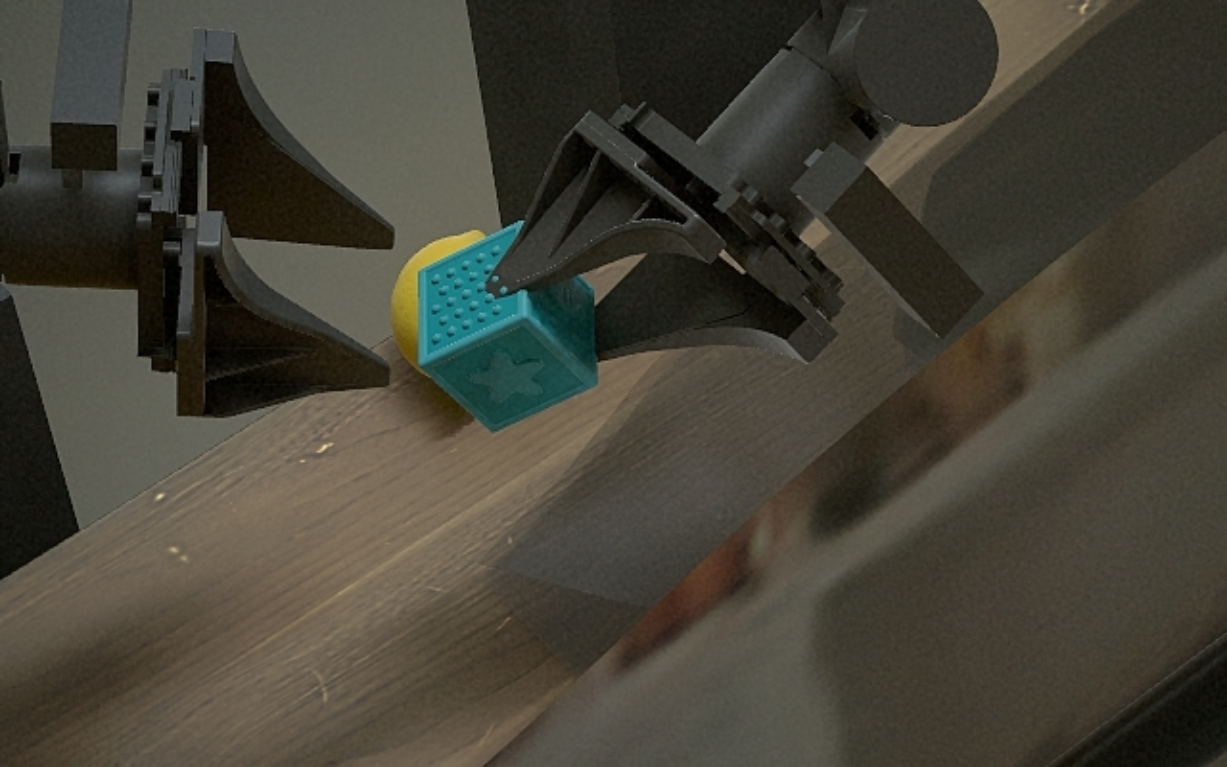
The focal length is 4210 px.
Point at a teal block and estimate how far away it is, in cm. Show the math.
Location: (524, 340)
Opposite edges: (468, 245), (544, 410)
Apparent span = sqrt((544 - 468)^2 + (410 - 245)^2) = 182 px
True span: about 7.5 cm
Distance = focal length * true span / apparent span = 4210 * 7.5 / 182 = 173.5 cm
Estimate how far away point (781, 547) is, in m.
0.750
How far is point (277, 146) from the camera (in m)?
1.719
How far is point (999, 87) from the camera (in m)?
2.033
